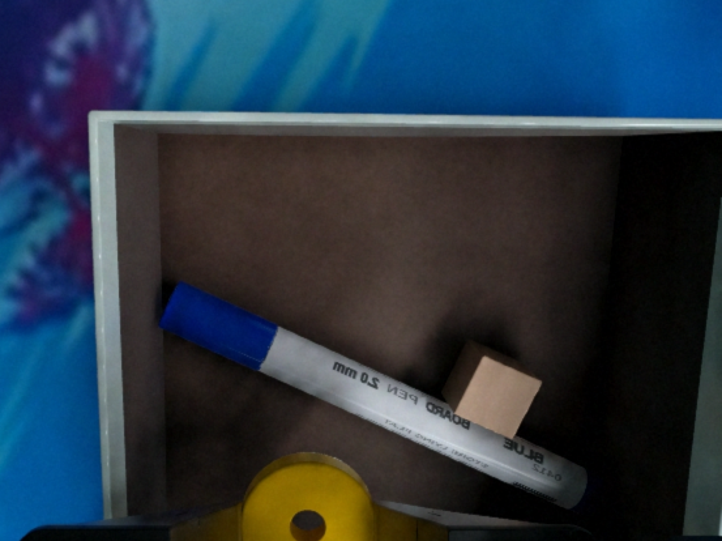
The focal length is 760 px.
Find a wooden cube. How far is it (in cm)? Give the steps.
Position in the image: (502, 404)
Opposite edges: (451, 370), (528, 408)
Size in pixels = sqrt((528 - 451)^2 + (408 - 370)^2) = 86 px
Real size ≈ 2.7 cm
Distance from the camera = focal length * real size / size in pixels = 760 * 2.7 / 86 = 23.9 cm
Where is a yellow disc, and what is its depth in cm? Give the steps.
Position in the image: (304, 484)
Opposite edges: (241, 520), (373, 520)
Size in pixels = 373 - 241 = 132 px
Real size ≈ 3.5 cm
Distance from the camera = focal length * real size / size in pixels = 760 * 3.5 / 132 = 20.2 cm
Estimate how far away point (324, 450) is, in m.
0.247
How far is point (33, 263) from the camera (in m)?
0.236
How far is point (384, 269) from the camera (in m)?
0.237
